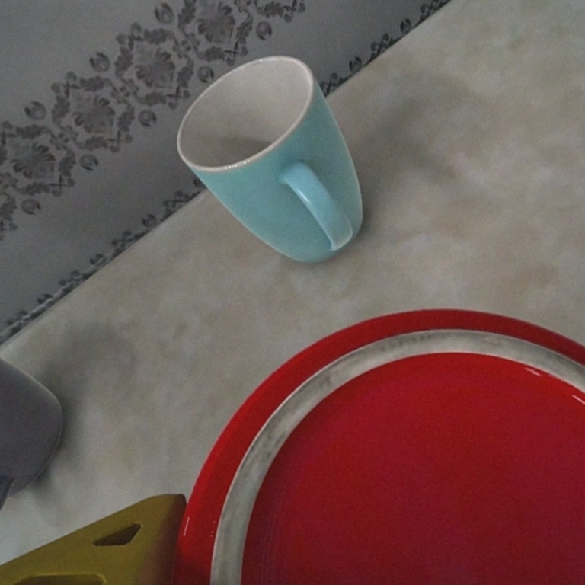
To reach the light blue mug at pixel (261, 167), the hand has to go left.
